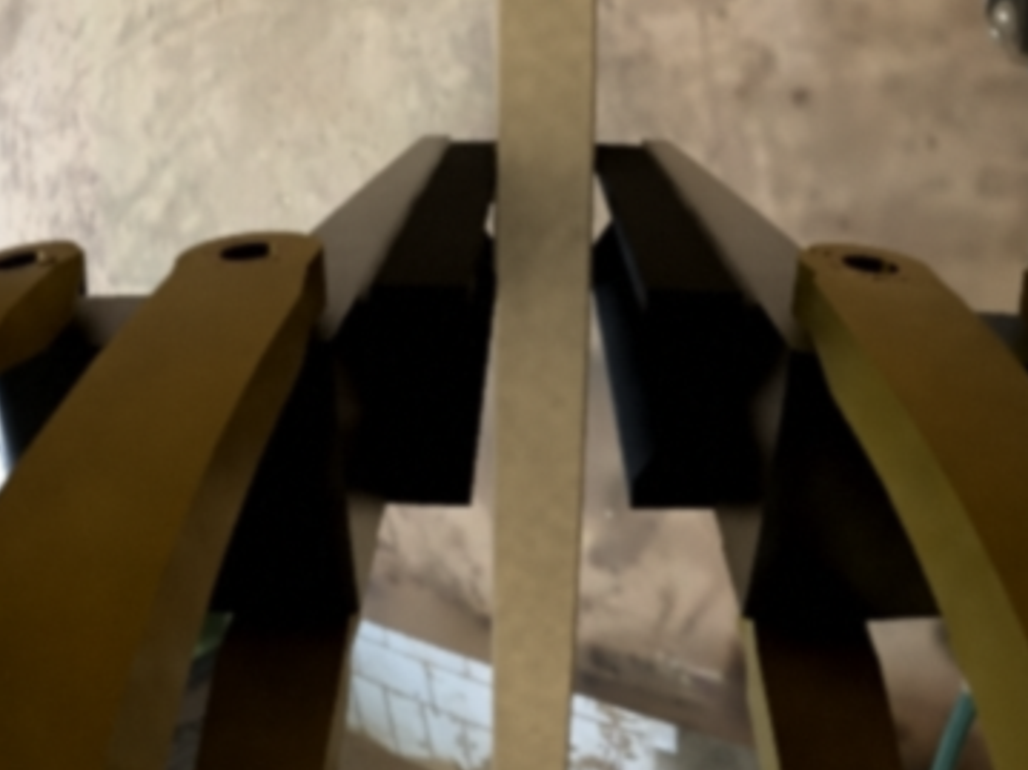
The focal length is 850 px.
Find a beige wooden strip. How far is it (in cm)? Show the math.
Location: (545, 67)
Edges: (492, 258), (592, 259)
Span in the image = sqrt((592 - 492)**2 + (259 - 258)**2) = 100 px
Actual span ~ 1.4 cm
Depth = focal length * actual span / span in the image = 850 * 1.4 / 100 = 11.9 cm
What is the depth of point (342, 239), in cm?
7.3
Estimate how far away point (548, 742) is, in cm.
14.4
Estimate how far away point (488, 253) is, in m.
0.122
